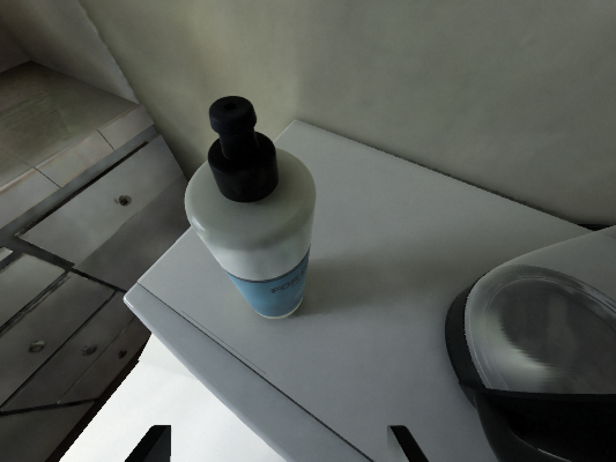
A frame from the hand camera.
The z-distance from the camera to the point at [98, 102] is 23.6 in.
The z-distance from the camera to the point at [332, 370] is 8.7 in.
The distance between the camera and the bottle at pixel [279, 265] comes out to 4.4 in.
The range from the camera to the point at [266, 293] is 5.8 in.
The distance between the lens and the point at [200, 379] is 8.3 in.
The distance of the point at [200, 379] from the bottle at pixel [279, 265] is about 7.2 in.
